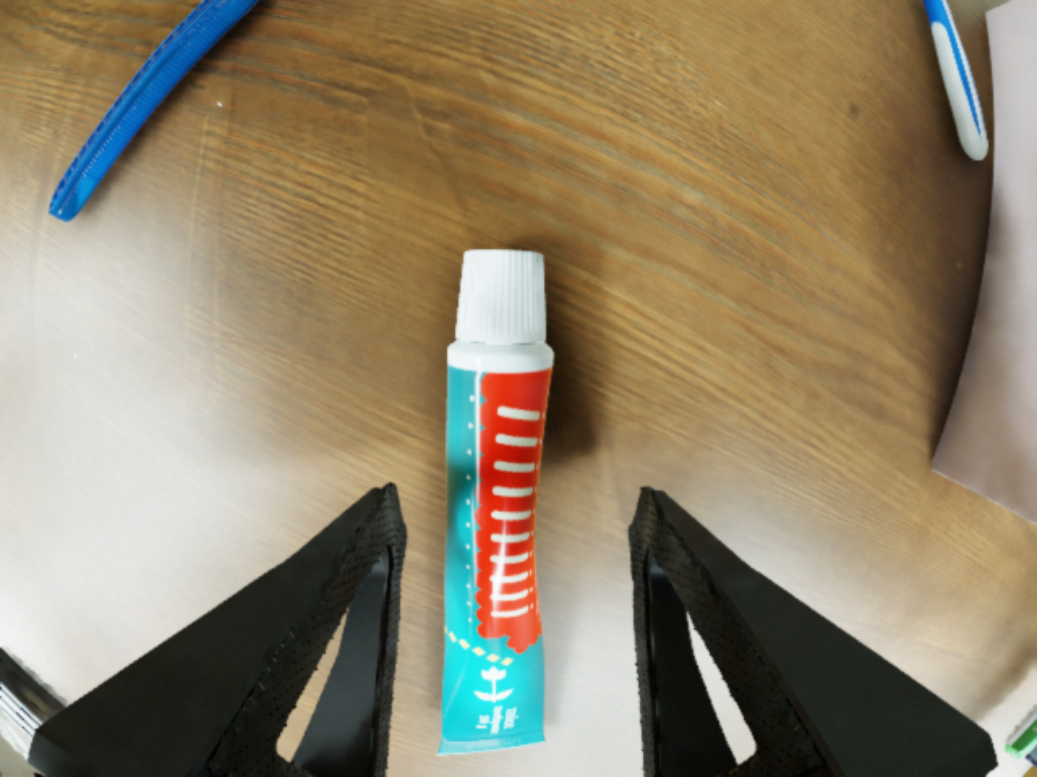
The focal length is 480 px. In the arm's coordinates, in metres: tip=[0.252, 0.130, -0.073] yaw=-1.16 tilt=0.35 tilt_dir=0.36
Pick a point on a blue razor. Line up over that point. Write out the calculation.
Blue razor: pixel (72, 193)
Spot straight below the gripper: (518, 481)
Offset right in the image ≈ -0.126 m
Offset up in the image ≈ 0.077 m
Image right, in the arm's axes = (cos(yaw), sin(yaw)) = (cos(-1.16), sin(-1.16)) = (0.399, -0.917)
Image up, in the arm's axes = (-sin(yaw), cos(yaw)) = (0.917, 0.399)
Move = offset right × image right + offset up × image up = -0.126 × (0.399, -0.917) + 0.077 × (0.917, 0.399) = (0.020, 0.146) m
New position = tip + move = (0.252, 0.130) + (0.020, 0.146) = (0.272, 0.276) m
Length of the move = √(0.020² + 0.146²) = 0.147 m
Lined up to begin with (within 0.02 m)? 0.147 ≥ 0.02, so no
